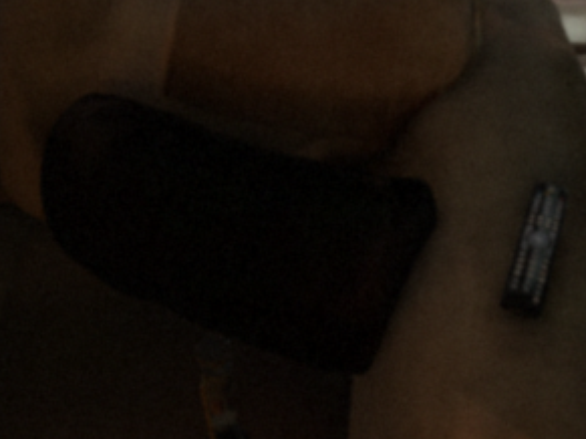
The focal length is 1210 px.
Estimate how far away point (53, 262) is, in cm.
178.9
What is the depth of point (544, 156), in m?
1.591
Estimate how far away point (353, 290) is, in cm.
142.3
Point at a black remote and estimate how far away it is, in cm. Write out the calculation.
Location: (528, 284)
Edge pixels: (516, 243), (555, 255)
Span in the image = √((555 − 516)² + (255 − 243)²) = 41 px
True span ≈ 4.8 cm
Distance = focal length × true span ÷ span in the image = 1210 × 4.8 ÷ 41 = 141.7 cm
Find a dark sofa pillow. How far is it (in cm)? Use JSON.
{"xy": [307, 244], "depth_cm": 143.8}
